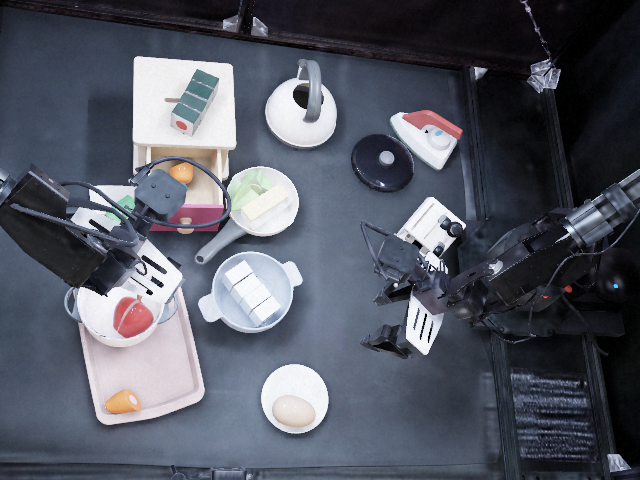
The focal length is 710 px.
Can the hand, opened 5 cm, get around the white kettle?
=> nope
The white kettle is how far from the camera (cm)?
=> 114.9 cm
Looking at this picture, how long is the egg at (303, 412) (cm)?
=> 6.1 cm
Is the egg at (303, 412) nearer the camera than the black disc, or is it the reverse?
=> the egg
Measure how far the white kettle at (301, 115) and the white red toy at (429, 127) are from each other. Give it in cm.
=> 24.5 cm
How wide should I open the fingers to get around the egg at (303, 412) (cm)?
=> 4.2 cm
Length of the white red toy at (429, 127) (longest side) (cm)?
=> 12.0 cm
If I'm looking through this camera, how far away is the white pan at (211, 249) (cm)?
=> 105.5 cm
